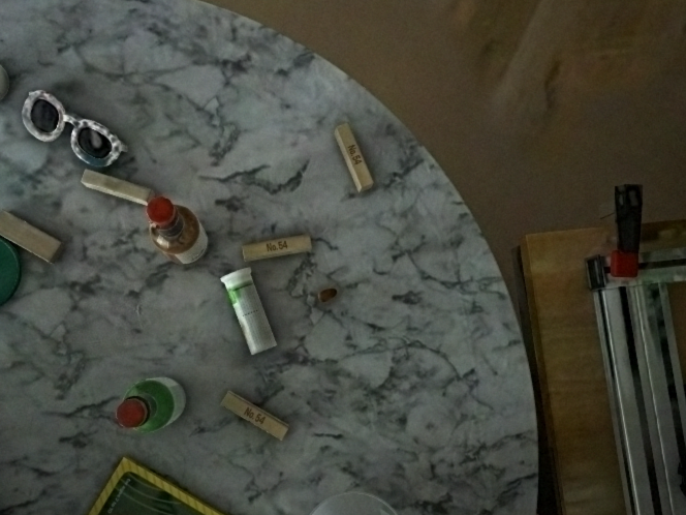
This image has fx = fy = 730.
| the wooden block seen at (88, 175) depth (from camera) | 76.9 centimeters |
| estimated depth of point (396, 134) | 83.3 centimeters |
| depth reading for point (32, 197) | 78.6 centimeters |
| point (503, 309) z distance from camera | 81.7 centimeters |
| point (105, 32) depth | 81.8 centimeters |
